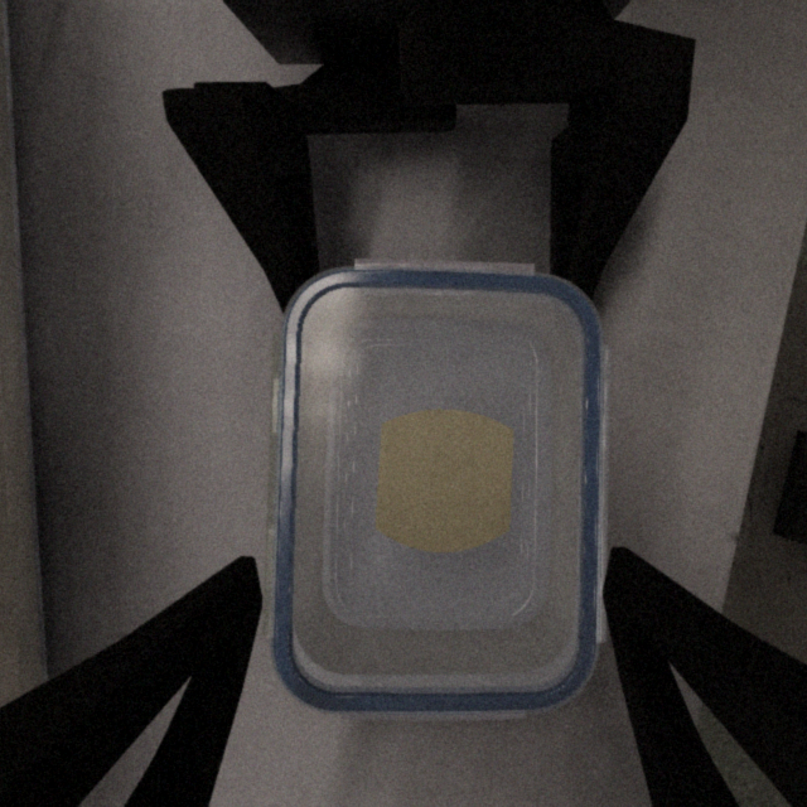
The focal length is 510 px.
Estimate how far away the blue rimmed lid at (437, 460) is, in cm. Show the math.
Real size ≈ 12.4 cm
Endpoints: (432, 721), (441, 261)
Apparent size = √((441 − 432)² + (721 − 261)²) = 460 px
Distance from the camera = focal length × real size / apparent size = 510 × 12.4 / 460 = 13.7 cm
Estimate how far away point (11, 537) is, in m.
0.168
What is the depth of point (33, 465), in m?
0.182
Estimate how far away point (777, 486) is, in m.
0.586
